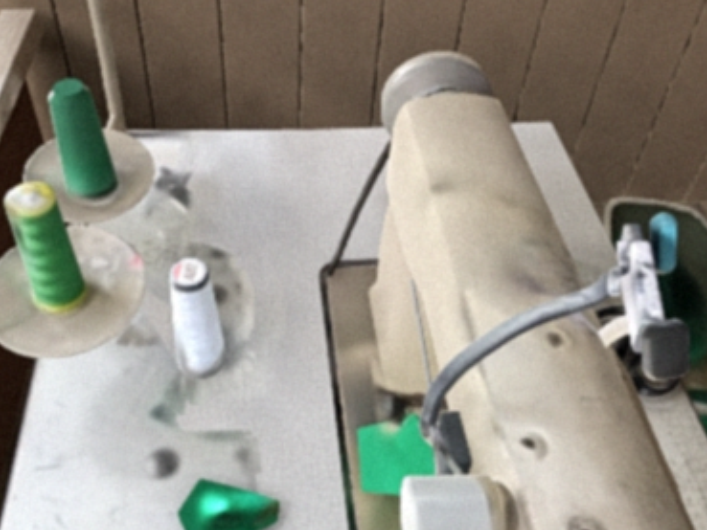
What's the as-the-crow-flies distance from pixel column 462, row 381 to the green thread spool at column 27, row 219? Use cm.
=> 30.4
Is the white machine lamp at column 478, row 507 set back farther from the camera than the white thread cone at column 192, row 324? Reply YES or NO.
=> NO
camera to the green thread cone at column 89, row 167 longer than camera to the green thread spool at column 27, row 219? Reply YES or NO.
=> YES
does the camera sit more than 130 cm from the green offcut at column 217, row 502
Reply YES or NO.
=> NO
Roughly how far is the white machine lamp at column 478, row 507 from pixel column 430, row 98 in the actual scene? Use cm.
=> 30.0
If I'm looking through this camera, how far away is pixel column 430, row 98? Use cm.
=> 54.0
